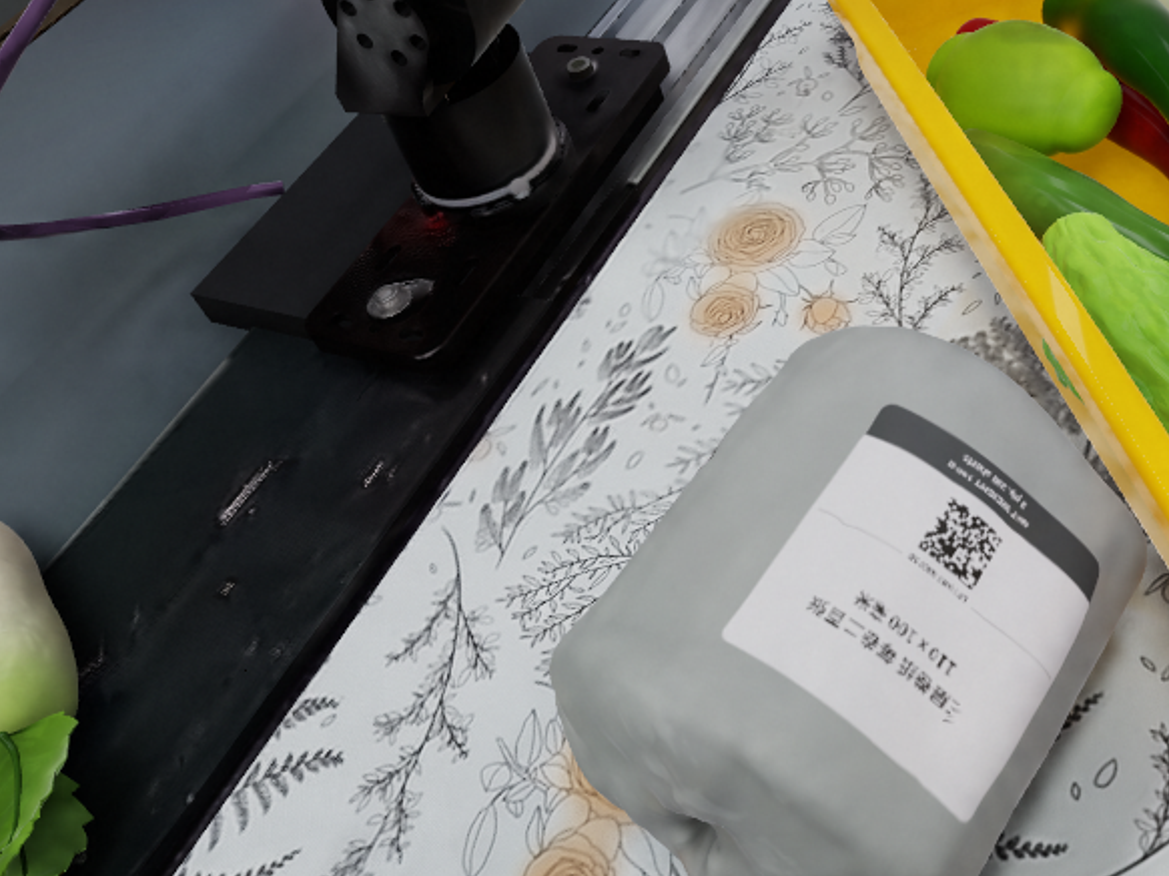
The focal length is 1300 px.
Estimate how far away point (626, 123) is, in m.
0.57
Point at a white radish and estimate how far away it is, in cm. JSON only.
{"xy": [7, 680], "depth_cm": 39.7}
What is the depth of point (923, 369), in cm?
30.7
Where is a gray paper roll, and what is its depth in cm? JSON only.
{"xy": [835, 768], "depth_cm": 25.8}
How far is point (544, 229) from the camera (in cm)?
53.0
